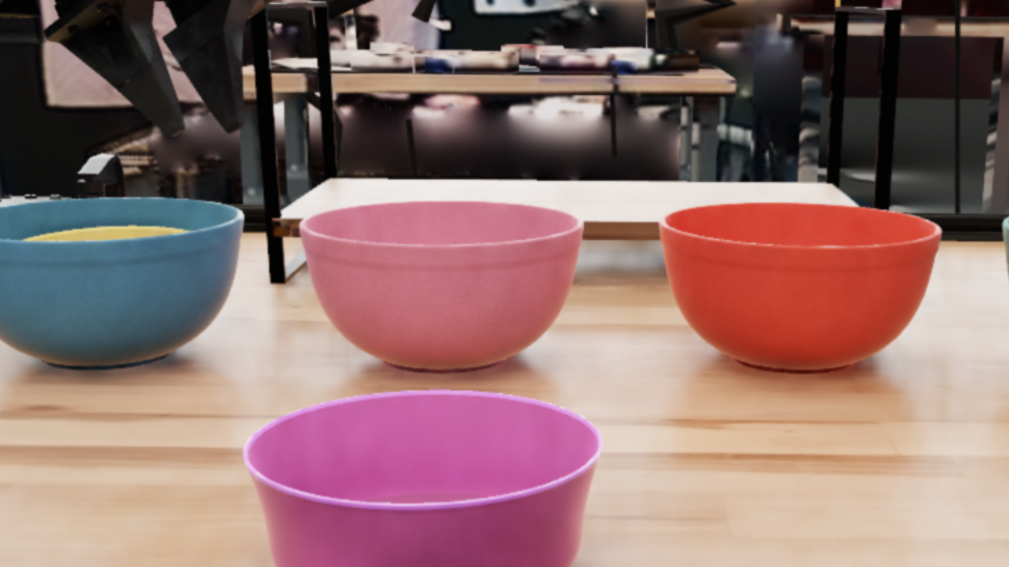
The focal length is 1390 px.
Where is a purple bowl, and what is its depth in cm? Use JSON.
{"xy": [345, 490], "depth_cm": 50.4}
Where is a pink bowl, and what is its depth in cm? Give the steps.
Location: (429, 315)
Endpoints: (313, 286), (571, 286)
Span in pixels = 571 - 313 = 258 px
True span ≈ 12.9 cm
Depth = focal length * true span / span in pixels = 1390 * 12.9 / 258 = 69.5 cm
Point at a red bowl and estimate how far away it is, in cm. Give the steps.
Location: (812, 298)
Endpoints: (670, 288), (926, 288)
Span in pixels = 926 - 670 = 256 px
True span ≈ 12.9 cm
Depth = focal length * true span / span in pixels = 1390 * 12.9 / 256 = 70.0 cm
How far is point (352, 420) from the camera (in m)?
0.505
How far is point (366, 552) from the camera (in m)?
0.412
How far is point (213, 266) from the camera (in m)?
0.703
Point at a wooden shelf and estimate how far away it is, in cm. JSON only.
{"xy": [632, 214], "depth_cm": 93.4}
